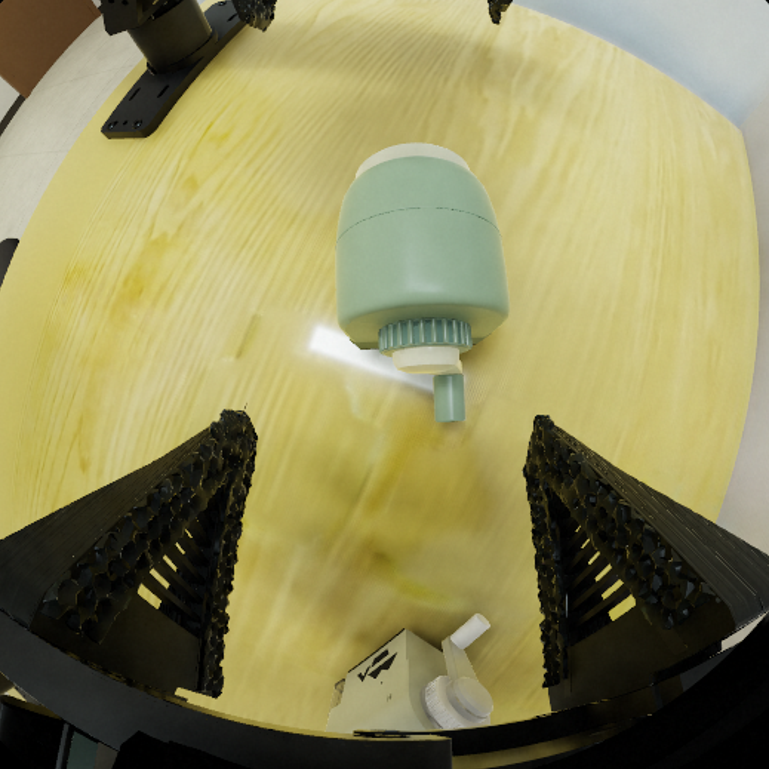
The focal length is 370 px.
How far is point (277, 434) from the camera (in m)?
0.176
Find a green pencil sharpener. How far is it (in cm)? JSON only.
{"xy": [417, 221], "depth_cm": 10.2}
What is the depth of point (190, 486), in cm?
6.6
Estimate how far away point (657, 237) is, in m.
0.179
